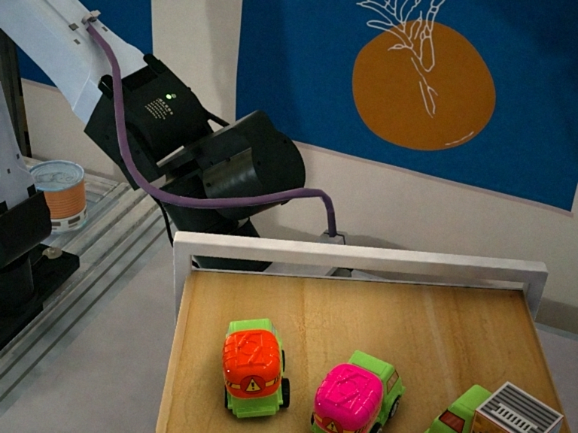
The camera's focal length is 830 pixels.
Query: How far does the toy car at pixel x=263, y=379 lie from the point of view of this shot? A rough figure will do. Reply in plain English.
Result: 0.37m or so.
Query: Under 0.3m from the camera, the spot at x=541, y=289?
Result: No
Query: Ranking the spot at x=176, y=3 and the spot at x=184, y=296 by distance from the camera, which comes out farther? Reply in plain English.
Result: The spot at x=176, y=3 is the farther one.
